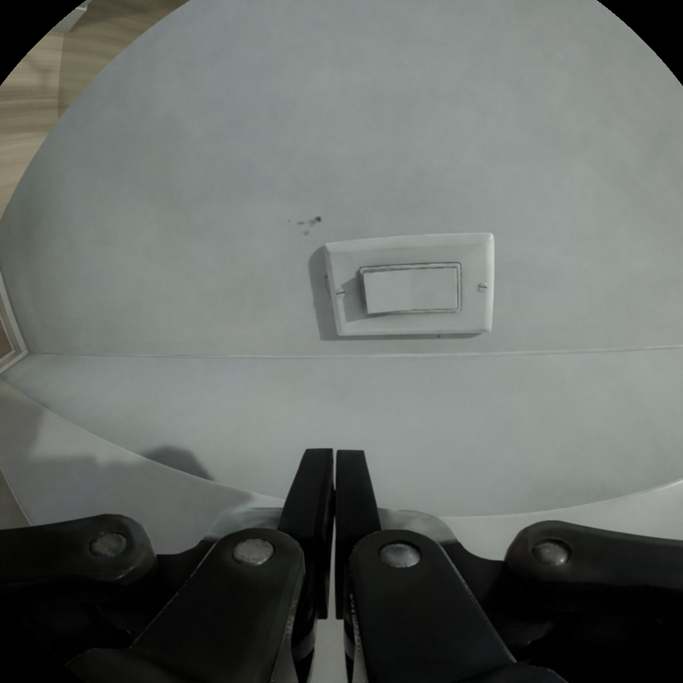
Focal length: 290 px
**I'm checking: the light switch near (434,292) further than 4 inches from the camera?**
Yep

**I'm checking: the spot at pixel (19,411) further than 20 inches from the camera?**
Nope

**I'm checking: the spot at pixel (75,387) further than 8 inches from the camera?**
Yep

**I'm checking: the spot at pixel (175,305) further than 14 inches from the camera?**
Nope

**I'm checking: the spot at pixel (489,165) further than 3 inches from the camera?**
Yep

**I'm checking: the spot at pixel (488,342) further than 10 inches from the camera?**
Nope

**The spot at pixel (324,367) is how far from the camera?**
From the viewpoint of this photo, the spot at pixel (324,367) is 8.8 inches away.

